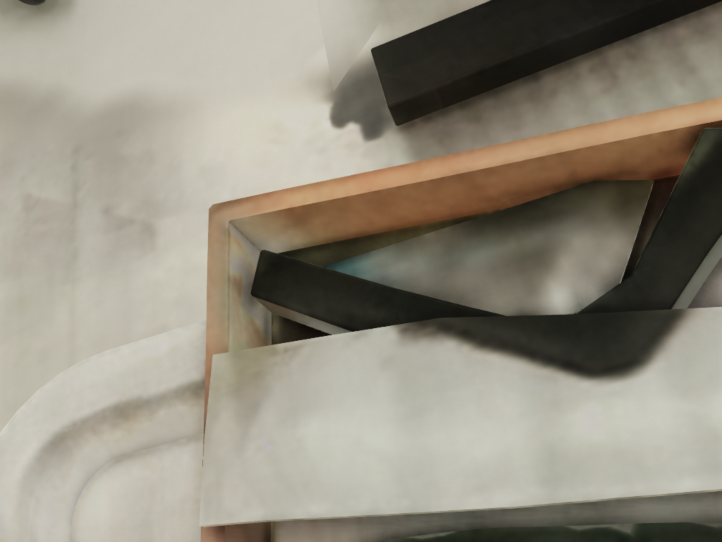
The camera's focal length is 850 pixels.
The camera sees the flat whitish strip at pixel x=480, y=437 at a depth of 15 cm.
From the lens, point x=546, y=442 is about 15 cm away.
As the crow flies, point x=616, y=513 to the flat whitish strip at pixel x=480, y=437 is 3 cm.
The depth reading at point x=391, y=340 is 16 cm.
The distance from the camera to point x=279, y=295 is 18 cm.
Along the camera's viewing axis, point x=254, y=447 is 16 cm out.
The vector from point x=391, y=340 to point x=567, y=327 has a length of 3 cm.
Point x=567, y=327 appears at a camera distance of 15 cm.
